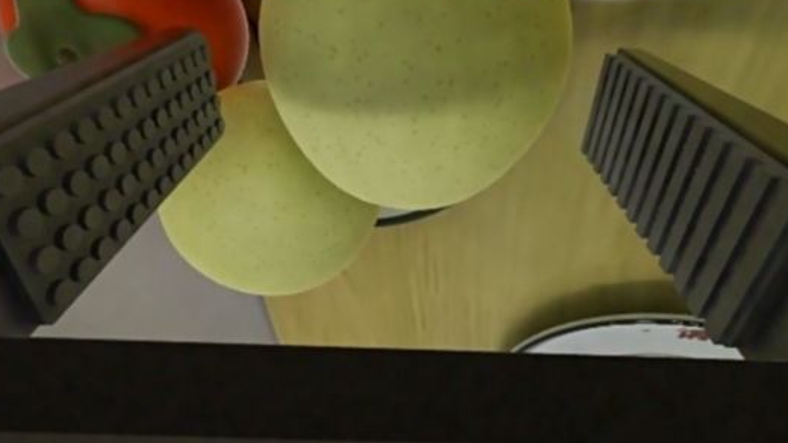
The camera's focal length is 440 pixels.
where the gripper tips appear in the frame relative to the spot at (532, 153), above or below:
Above
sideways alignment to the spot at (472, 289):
Right by 2.9 cm
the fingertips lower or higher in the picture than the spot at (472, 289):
Higher
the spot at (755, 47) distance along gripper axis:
2.7 cm
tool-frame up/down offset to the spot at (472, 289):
Down by 12.5 cm
